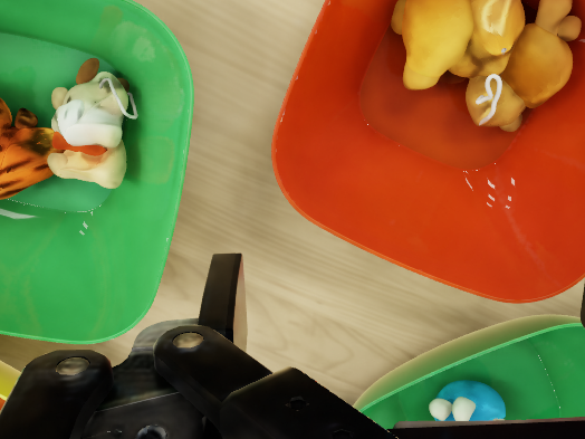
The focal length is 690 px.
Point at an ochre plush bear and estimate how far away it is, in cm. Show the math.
Position in the image: (463, 27)
Opposite edges: (403, 39), (524, 14)
Apparent span = sqrt((524 - 403)^2 + (39 - 14)^2) = 124 px
Physical span: about 6.5 cm
Distance from the camera = focal length * physical span / apparent span = 690 * 6.5 / 124 = 36.2 cm
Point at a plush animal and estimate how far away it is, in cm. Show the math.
Position in the image: (496, 105)
Opposite edges: (479, 126), (574, 16)
Apparent span = sqrt((574 - 479)^2 + (126 - 16)^2) = 145 px
Physical span: about 7.7 cm
Distance from the camera = focal length * physical span / apparent span = 690 * 7.7 / 145 = 36.6 cm
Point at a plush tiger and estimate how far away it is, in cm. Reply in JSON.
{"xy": [16, 158], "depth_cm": 39.9}
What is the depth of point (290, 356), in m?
0.490
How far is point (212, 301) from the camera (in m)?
0.134
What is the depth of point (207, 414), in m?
0.102
